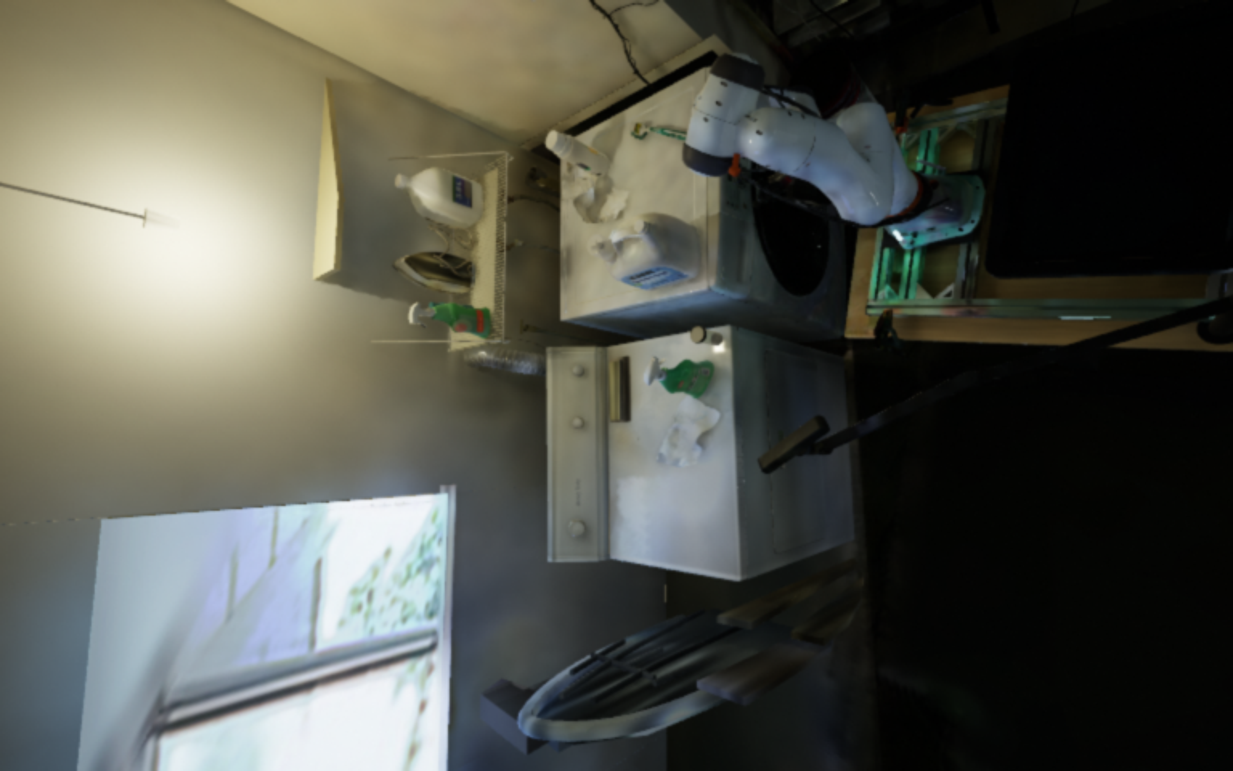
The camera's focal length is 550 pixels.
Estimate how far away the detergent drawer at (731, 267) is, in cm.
158.3
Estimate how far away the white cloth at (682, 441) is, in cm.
179.3
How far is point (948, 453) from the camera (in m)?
2.018
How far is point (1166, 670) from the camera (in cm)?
160.1
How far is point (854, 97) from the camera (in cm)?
193.9
